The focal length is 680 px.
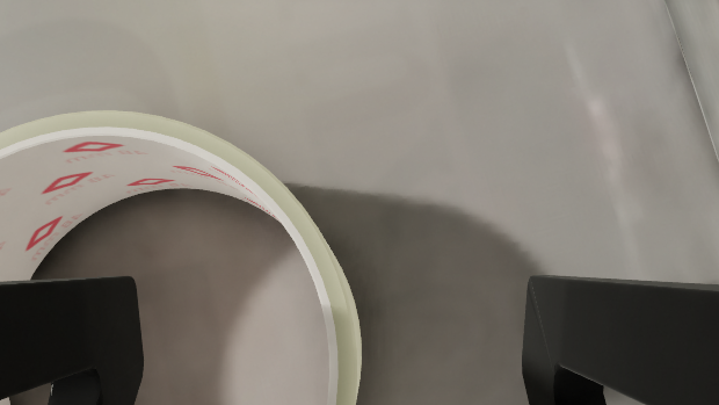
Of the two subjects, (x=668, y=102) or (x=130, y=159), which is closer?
(x=130, y=159)

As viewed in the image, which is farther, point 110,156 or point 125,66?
point 125,66

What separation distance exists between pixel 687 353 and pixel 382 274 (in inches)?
4.38

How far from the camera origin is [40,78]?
168 millimetres

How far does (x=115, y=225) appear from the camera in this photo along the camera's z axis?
0.162 metres

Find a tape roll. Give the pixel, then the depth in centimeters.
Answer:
(46,178), 13.0 centimeters

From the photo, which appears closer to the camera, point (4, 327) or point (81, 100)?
point (4, 327)

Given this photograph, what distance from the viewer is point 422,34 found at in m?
0.168

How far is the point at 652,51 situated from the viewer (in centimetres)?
16.6

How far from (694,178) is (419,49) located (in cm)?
7.2

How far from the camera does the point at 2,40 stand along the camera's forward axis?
17.0 cm

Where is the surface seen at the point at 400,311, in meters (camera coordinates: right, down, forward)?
(0.009, 0.025, 0.157)

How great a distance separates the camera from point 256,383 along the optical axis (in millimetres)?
155

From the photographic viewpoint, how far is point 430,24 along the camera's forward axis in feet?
0.553

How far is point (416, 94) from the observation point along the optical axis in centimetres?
16.6

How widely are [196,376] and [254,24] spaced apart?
0.280 feet

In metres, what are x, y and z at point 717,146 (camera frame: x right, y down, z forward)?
(0.084, -0.013, 0.160)
